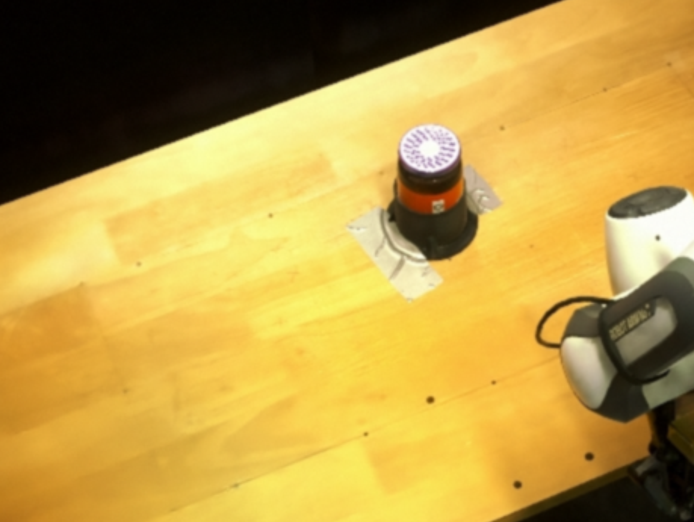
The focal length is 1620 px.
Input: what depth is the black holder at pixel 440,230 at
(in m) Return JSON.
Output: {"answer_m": 1.78}
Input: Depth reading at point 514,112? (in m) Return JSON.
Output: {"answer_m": 1.91}
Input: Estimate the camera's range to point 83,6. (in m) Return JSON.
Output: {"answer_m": 2.05}
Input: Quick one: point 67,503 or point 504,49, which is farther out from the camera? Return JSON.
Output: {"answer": "point 504,49"}
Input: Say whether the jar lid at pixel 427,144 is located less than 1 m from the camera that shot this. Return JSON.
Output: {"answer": false}
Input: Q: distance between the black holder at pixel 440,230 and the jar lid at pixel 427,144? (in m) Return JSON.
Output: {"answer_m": 0.11}
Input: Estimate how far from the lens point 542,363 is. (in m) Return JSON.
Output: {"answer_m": 1.72}
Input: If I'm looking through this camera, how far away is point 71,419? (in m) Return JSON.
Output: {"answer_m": 1.71}
